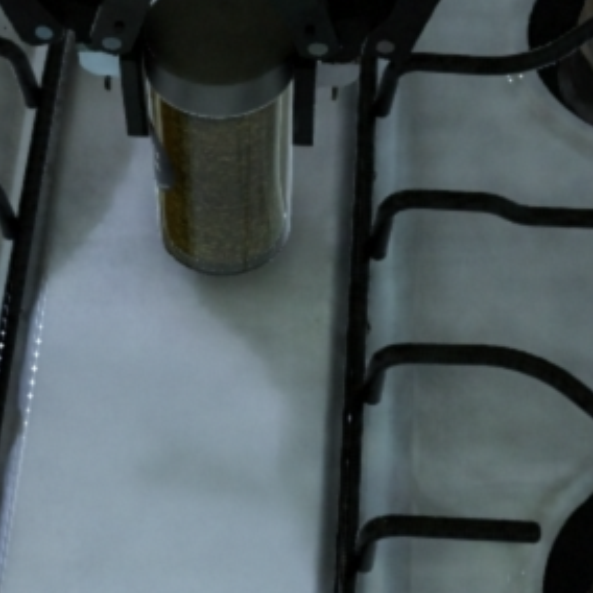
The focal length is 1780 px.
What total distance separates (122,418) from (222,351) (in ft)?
0.13

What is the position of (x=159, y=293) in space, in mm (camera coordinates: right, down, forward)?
(-44, -1, 579)

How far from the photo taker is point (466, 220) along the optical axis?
62.7cm

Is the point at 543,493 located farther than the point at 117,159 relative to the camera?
No

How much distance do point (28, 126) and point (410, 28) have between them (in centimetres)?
20.1

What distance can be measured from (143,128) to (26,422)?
3.92 inches

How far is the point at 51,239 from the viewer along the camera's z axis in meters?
0.59

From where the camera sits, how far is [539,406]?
23.01 inches

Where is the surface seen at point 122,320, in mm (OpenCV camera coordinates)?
(-56, 8, 573)

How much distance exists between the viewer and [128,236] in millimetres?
591

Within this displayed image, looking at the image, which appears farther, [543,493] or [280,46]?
[543,493]

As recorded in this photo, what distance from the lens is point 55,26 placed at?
491 millimetres

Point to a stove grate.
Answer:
(13,289)

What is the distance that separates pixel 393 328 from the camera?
0.60 metres

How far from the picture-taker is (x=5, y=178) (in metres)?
0.64

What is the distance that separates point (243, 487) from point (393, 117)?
0.556 ft

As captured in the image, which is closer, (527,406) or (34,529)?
(34,529)

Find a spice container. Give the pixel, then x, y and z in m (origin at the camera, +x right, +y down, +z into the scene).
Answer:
(243,214), at (-0.016, -0.025, 0.542)

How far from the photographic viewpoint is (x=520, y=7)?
2.226ft
